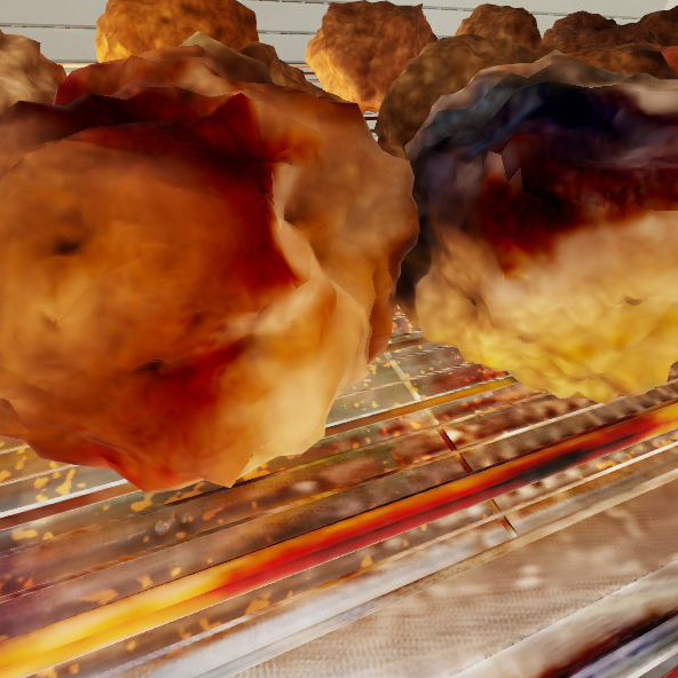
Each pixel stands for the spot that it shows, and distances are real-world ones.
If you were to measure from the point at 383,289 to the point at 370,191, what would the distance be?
0.059 ft

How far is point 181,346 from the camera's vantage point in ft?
0.206

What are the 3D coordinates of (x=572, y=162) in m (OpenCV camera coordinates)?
(0.044, -0.033, 0.090)

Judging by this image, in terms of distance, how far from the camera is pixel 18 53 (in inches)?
6.12

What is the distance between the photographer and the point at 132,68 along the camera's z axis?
8.1 centimetres

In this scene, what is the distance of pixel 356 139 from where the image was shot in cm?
8.1

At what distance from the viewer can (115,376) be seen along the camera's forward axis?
64 millimetres

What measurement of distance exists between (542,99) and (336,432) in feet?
0.270

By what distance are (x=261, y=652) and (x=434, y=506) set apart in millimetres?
144

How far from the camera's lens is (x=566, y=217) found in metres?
0.086

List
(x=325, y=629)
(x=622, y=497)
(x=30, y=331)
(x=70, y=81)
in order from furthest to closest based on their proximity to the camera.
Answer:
1. (x=622, y=497)
2. (x=325, y=629)
3. (x=70, y=81)
4. (x=30, y=331)

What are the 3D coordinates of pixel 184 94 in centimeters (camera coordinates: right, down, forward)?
(-2.4, -3.8, 7.4)

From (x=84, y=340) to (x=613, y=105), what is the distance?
0.103 meters

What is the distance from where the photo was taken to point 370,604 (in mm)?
191

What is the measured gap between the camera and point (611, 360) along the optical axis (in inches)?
3.86

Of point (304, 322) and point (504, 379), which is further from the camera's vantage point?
point (504, 379)

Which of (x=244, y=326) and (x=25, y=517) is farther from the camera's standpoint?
(x=25, y=517)
